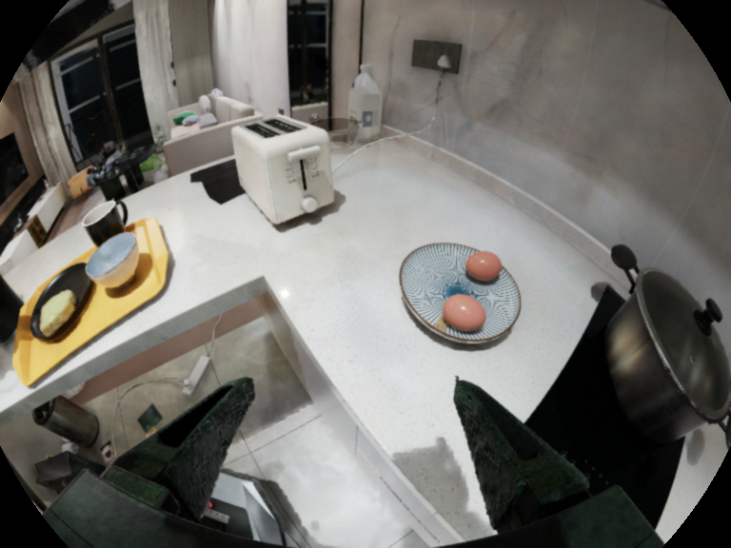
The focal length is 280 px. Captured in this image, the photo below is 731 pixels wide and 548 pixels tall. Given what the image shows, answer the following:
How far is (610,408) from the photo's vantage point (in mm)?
247

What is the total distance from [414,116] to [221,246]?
67.7 cm

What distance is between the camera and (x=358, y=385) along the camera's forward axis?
0.296m

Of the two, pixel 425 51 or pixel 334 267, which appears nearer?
pixel 334 267

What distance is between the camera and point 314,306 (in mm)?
373

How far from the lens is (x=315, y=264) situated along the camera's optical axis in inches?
16.95

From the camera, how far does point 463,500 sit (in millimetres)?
202

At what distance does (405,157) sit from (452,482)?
2.571 feet

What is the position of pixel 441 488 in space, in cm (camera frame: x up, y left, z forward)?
(-21.5, -7.6, 21.3)

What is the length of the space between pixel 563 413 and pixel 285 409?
1042 mm

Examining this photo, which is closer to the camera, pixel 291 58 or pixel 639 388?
pixel 639 388

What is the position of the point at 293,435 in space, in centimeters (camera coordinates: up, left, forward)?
(-64.1, 28.6, 95.4)

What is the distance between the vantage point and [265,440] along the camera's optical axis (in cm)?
92.6

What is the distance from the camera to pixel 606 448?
0.209 m

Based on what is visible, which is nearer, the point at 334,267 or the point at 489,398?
the point at 489,398

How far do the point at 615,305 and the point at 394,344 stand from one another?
0.447 m

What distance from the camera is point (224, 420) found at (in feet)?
0.252
